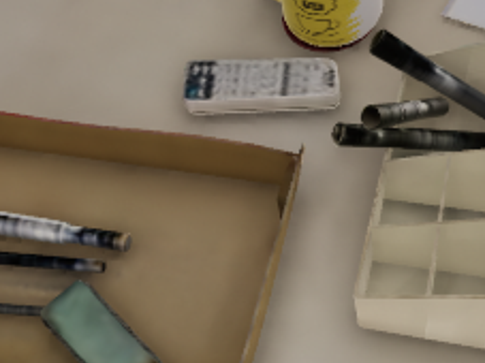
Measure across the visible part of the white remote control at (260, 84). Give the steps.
Physical size: about 14.2 cm
Edges: (181, 87), (339, 83)
Size in the image = sqrt((339 - 181)^2 + (87 - 83)^2) = 158 px
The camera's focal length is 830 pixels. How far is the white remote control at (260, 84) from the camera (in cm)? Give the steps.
Distance = focal length * physical size / size in the image = 830 * 14.2 / 158 = 74.6 cm
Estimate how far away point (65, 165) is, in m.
0.757
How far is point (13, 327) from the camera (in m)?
0.688
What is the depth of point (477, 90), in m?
0.688
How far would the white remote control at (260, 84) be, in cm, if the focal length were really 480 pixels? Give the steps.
Distance = focal length * physical size / size in the image = 480 * 14.2 / 158 = 43.1 cm
